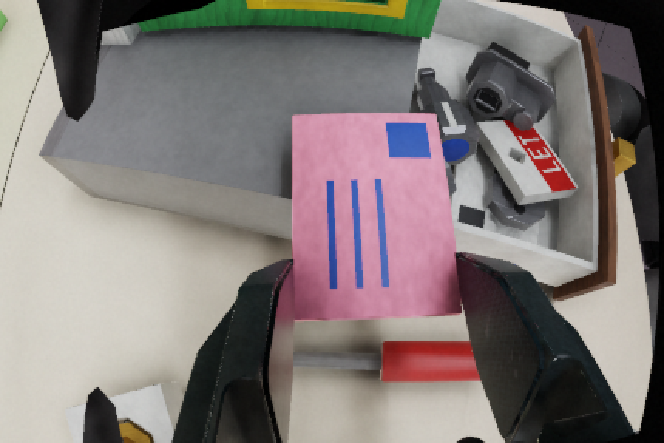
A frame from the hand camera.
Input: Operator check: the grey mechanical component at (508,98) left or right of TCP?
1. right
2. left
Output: 1
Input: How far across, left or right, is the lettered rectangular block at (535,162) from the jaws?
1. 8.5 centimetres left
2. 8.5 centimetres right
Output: 2
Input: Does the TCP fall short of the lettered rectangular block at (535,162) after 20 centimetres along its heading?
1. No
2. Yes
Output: 1
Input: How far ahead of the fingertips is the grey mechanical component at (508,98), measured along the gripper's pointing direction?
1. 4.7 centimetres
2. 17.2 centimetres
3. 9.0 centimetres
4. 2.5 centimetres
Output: 3
